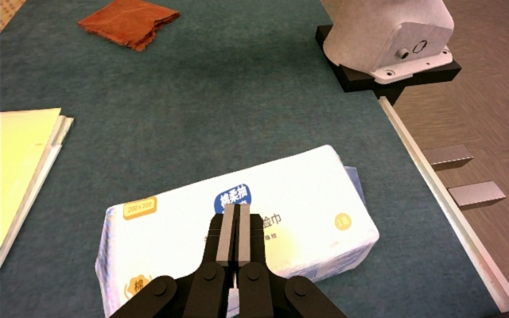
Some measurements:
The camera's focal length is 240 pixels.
What forward distance along the tool axis separates the fingertips from point <196, 185> in centimeters?
7.1 cm.

What distance lies between point <129, 221> and the tips of the gripper in centimeters?
11.0 cm.

Along the gripper's pointing direction, how far is the fingertip plane from point <377, 79> in centimeters?
31.3 cm.

To center the gripper on point <377, 79>, go left or right?
Right.

